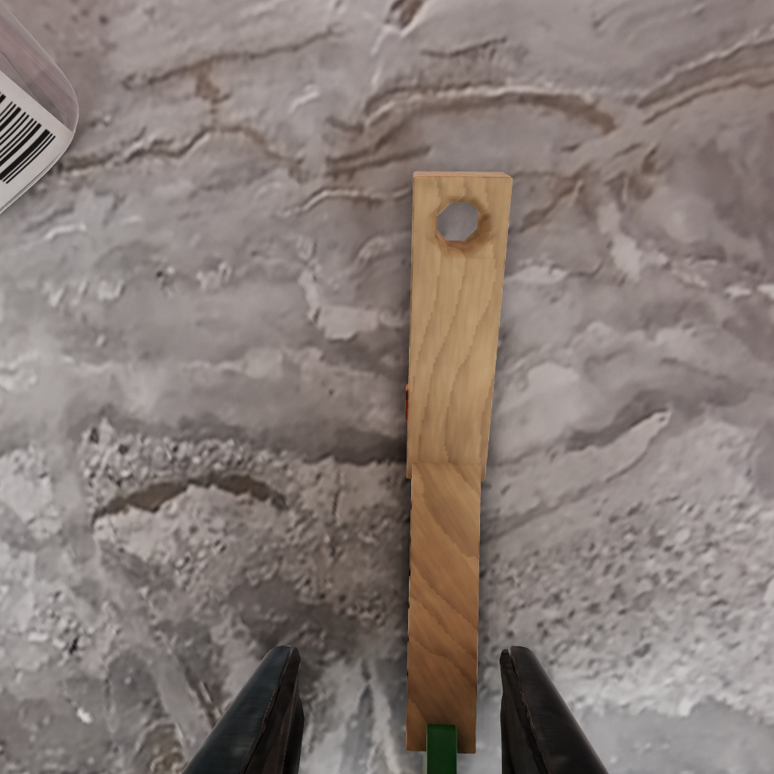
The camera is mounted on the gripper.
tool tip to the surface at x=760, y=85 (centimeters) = 14
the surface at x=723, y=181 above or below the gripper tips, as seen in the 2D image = above
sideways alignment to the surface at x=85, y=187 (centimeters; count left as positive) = 7
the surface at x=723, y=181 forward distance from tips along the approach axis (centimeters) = 6
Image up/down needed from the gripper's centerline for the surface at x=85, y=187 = up
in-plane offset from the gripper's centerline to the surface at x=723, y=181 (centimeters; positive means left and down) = [-6, -7]
